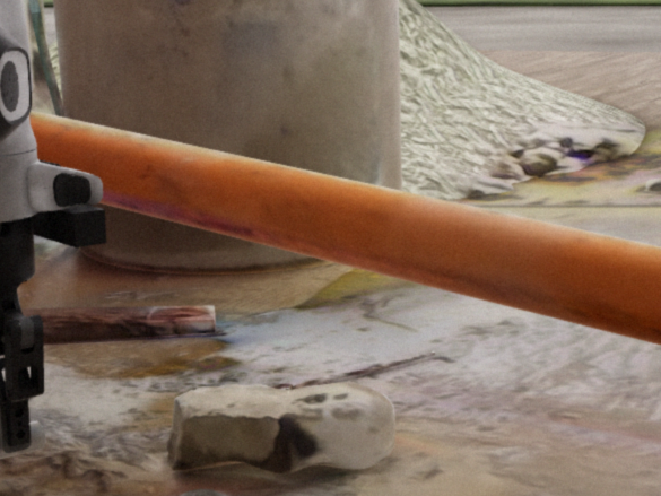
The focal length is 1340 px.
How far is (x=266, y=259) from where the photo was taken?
83.21 inches

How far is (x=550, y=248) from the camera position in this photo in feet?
3.847

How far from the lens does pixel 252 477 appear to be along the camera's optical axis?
1.350 metres

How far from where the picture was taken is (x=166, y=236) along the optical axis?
2.114m

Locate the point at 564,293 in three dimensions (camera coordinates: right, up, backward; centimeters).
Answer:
(20.3, -3.9, -116.2)

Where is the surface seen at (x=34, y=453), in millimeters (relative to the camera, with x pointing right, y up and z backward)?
(-319, -222, -1440)

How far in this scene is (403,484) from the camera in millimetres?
1316

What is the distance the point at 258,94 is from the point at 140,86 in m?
0.183

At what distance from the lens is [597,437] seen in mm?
1391

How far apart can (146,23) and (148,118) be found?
0.145 metres

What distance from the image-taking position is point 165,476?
1372mm

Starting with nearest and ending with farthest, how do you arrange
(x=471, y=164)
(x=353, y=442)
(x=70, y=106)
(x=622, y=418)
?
1. (x=353, y=442)
2. (x=622, y=418)
3. (x=70, y=106)
4. (x=471, y=164)

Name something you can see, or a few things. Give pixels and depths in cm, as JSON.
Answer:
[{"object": "grey chunk", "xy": [277, 420], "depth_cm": 130.9}, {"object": "dark wooden stake", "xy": [114, 321], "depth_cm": 178.6}, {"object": "thin strip", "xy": [43, 44], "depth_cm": 226.1}, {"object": "long orange pole", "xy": [241, 196], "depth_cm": 132.6}]

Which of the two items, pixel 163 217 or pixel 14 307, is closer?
pixel 14 307

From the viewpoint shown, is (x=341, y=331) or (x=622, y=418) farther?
(x=341, y=331)

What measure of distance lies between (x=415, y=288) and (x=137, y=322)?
17.27 inches

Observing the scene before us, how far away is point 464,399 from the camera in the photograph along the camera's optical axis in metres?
1.517

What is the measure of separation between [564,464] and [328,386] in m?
0.251
